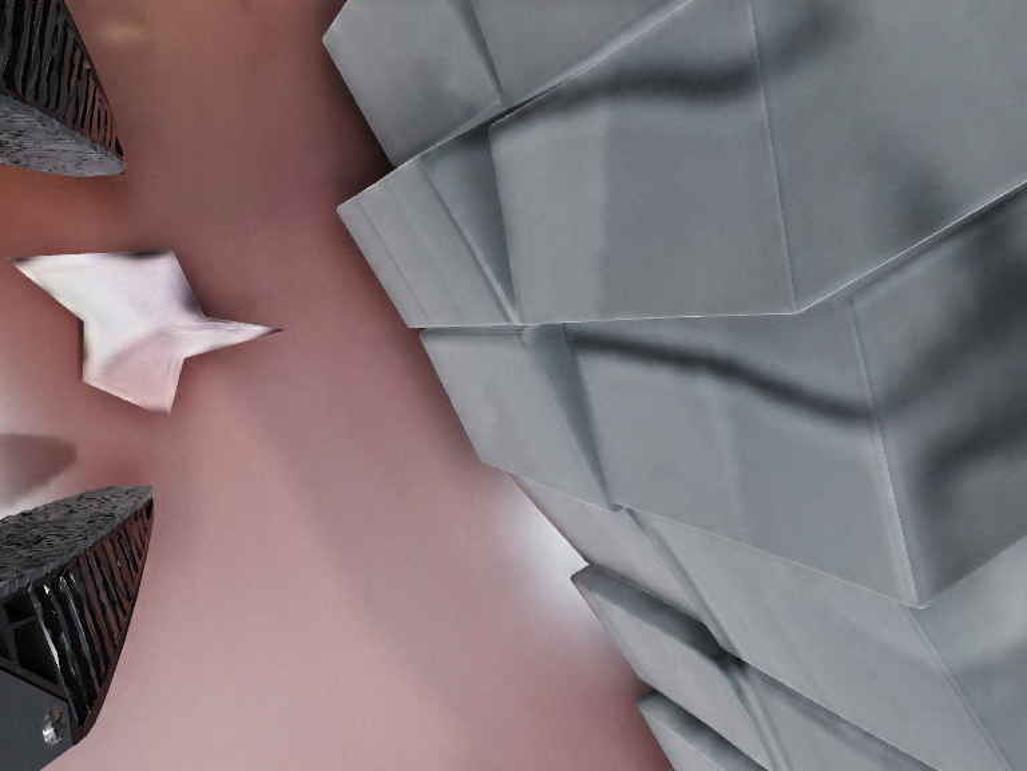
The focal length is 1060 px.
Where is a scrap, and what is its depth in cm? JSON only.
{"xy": [119, 354], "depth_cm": 21.0}
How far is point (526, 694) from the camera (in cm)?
24.6
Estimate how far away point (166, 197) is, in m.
0.216
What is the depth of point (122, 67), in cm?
21.2
